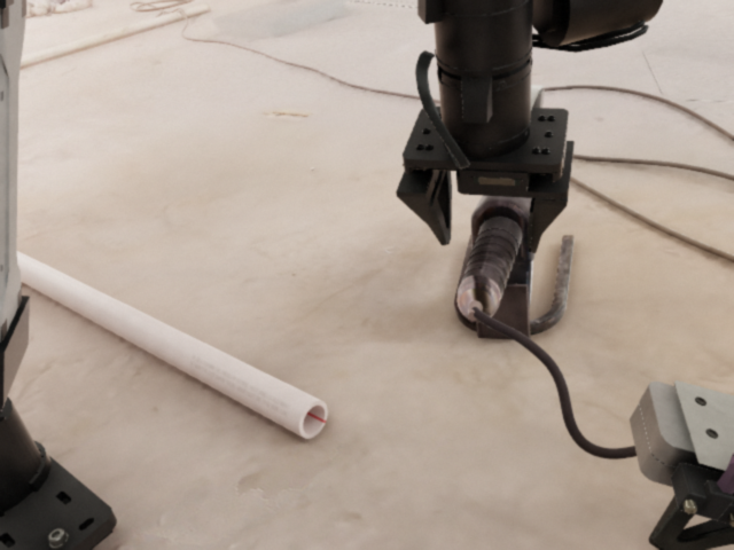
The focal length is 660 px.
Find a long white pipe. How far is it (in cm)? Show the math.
Position in the image: (122, 321)
Opposite edges: (160, 358), (175, 328)
Size in the image = sqrt((175 - 160)^2 + (358 - 328)^2) = 34 px
Physical size: about 3.1 cm
Depth = focal length * physical size / size in the image = 660 * 3.1 / 34 = 60.2 cm
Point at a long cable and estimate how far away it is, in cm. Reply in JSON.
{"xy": [635, 213], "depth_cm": 73.1}
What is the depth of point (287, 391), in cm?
52.1
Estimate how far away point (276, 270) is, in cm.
75.5
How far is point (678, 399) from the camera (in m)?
0.30
